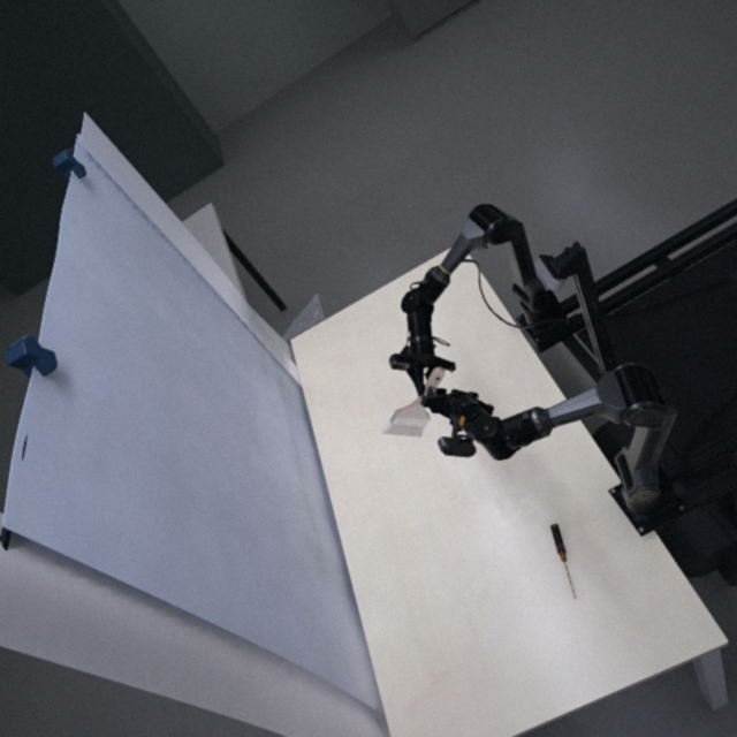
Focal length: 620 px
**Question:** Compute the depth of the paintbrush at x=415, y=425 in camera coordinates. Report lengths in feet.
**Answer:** 4.9ft

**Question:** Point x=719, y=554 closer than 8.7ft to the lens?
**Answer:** Yes

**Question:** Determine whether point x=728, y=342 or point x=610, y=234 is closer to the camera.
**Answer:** Point x=728, y=342

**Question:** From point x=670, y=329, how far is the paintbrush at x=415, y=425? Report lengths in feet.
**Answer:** 2.3ft

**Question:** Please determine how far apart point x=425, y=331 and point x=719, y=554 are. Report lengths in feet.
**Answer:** 3.6ft

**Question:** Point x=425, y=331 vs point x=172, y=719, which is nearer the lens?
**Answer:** Point x=425, y=331

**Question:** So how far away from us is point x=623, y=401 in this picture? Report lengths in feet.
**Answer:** 3.3ft

